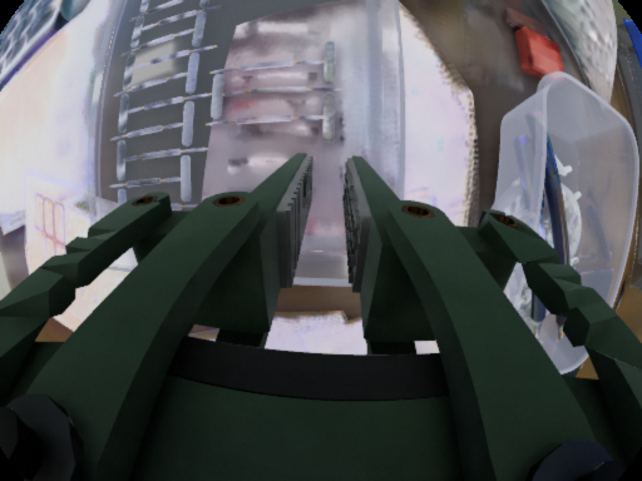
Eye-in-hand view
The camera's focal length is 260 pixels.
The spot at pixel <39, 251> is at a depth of 18 cm.
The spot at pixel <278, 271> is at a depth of 6 cm.
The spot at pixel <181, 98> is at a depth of 14 cm.
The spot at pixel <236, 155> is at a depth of 15 cm.
